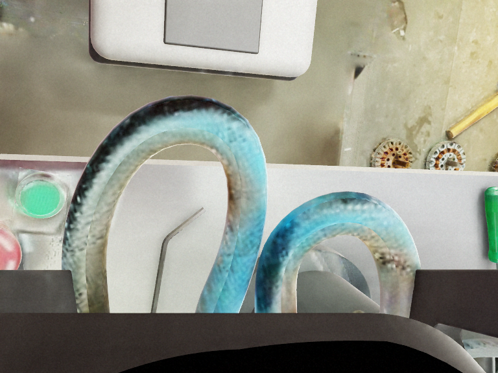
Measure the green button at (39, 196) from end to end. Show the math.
True size: about 2.3 cm
Endpoints: (31, 213), (47, 181)
Apparent size = sqrt((47 - 31)^2 + (213 - 181)^2) = 36 px
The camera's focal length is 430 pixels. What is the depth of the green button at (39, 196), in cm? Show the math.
Depth = focal length * true size / apparent size = 430 * 2.3 / 36 = 27.5 cm
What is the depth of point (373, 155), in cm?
128.1
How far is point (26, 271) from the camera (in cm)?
7.3
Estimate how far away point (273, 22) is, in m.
0.919
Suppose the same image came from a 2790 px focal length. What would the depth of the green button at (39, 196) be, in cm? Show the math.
Depth = focal length * true size / apparent size = 2790 * 2.3 / 36 = 178.2 cm
